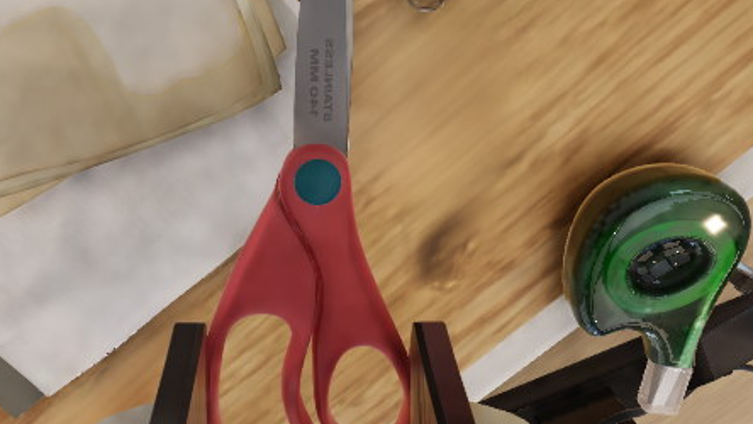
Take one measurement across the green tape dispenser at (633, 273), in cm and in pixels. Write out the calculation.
Physical size ≈ 4.8 cm
Endpoints: (566, 245), (713, 307)
Size in pixels = √((713 − 566)² + (307 − 245)²) = 160 px
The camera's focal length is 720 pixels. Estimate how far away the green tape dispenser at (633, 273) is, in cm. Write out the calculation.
Distance from the camera = focal length × physical size / size in pixels = 720 × 4.8 / 160 = 21.6 cm
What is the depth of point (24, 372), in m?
0.233
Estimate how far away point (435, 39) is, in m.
0.206
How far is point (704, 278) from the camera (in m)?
0.209
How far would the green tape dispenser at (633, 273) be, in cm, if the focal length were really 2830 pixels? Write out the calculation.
Distance from the camera = focal length × physical size / size in pixels = 2830 × 4.8 / 160 = 84.9 cm
